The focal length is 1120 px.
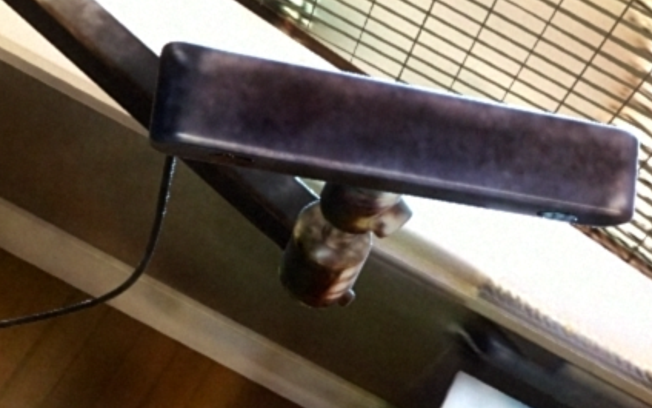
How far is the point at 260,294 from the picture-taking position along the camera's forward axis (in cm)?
149.5

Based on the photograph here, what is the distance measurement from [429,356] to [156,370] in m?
0.44

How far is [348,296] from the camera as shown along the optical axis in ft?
1.62

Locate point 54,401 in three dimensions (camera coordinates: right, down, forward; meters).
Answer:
(-0.375, 0.275, 1.598)

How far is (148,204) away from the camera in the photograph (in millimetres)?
1446

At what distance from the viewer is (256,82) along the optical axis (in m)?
0.37

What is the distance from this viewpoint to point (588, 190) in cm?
38.9

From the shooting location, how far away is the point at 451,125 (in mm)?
381

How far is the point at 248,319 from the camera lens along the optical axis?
1.56 meters

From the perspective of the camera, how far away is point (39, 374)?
1614 millimetres

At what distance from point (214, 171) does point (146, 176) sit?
92.7 cm

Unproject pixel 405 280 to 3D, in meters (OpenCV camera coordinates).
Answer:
(0.094, 0.091, 1.317)

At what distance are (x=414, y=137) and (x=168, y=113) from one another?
81 millimetres

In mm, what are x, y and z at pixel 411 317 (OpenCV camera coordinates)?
(105, 140, 1372)

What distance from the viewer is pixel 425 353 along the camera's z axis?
1421 millimetres
